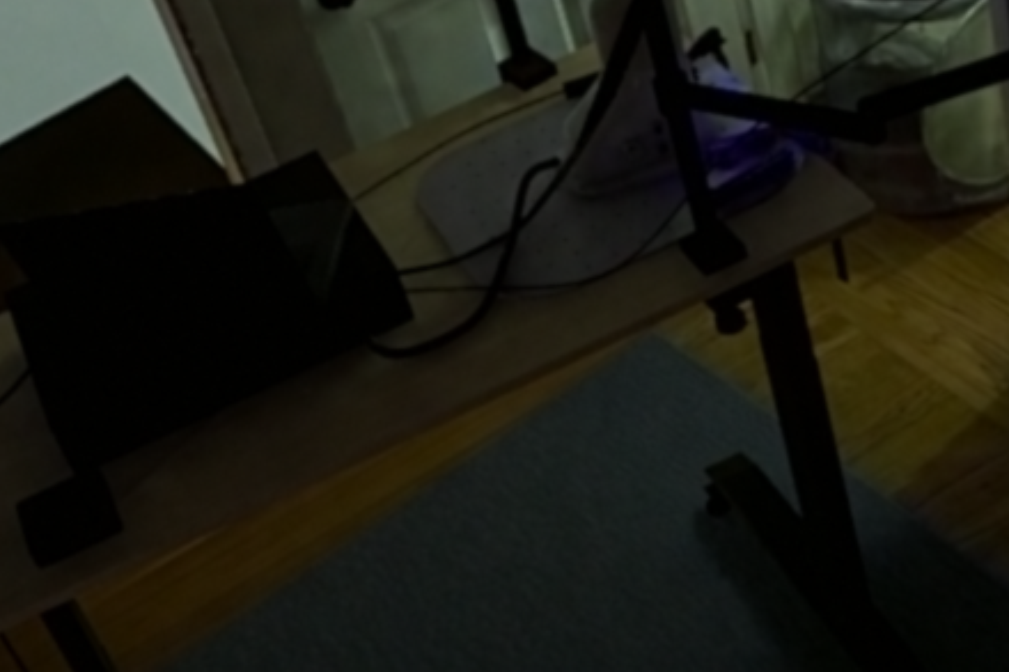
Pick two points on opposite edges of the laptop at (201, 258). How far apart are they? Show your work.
Real size ≈ 40.3 cm
Edges: (32, 285), (343, 237)
Apparent size = sqrt((343 - 32)^2 + (285 - 237)^2) = 315 px
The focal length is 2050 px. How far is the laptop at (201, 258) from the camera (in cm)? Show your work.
Depth = focal length * real size / apparent size = 2050 * 40.3 / 315 = 262.3 cm
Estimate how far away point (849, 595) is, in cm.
308.4
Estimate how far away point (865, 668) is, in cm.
313.5
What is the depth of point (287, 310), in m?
2.57
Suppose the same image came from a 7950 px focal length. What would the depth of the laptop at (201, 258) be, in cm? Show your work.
Depth = focal length * real size / apparent size = 7950 * 40.3 / 315 = 1017.1 cm
